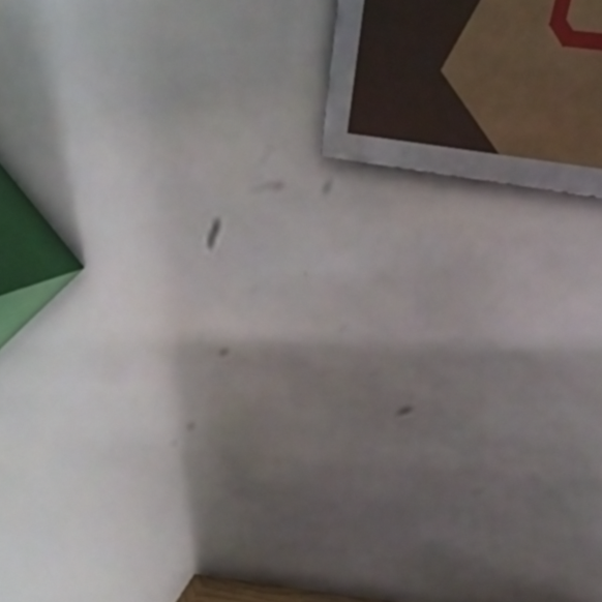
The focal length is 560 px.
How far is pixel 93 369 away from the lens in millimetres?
199

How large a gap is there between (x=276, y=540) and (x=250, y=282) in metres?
0.095

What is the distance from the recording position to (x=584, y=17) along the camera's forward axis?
0.420ft

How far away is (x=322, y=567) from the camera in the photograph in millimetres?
194

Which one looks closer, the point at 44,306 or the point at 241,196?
the point at 241,196

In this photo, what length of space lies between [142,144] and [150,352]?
2.59 inches

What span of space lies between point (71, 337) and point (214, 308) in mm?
56

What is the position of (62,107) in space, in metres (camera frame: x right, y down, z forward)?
(-0.070, -0.057, 0.176)

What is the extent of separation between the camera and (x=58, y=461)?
0.216 m

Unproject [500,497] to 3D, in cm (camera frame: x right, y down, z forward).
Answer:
(6.2, 6.1, 16.7)

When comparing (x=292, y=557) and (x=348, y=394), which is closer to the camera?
(x=348, y=394)

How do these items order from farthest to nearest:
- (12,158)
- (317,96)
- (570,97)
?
(12,158)
(317,96)
(570,97)

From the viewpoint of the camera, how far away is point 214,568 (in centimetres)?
20.9

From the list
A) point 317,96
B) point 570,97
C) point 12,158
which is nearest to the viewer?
point 570,97

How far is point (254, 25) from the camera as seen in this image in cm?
15.3

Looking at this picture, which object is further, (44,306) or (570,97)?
(44,306)

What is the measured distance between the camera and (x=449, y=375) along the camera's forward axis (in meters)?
0.162

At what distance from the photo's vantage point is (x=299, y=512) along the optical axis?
0.625 feet

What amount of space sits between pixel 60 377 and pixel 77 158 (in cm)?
7.7

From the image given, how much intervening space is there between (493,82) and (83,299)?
0.463 ft

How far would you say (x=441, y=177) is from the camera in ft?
0.489

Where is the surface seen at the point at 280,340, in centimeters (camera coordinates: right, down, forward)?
(-0.6, 1.3, 17.5)

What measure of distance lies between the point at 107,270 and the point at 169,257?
0.077ft
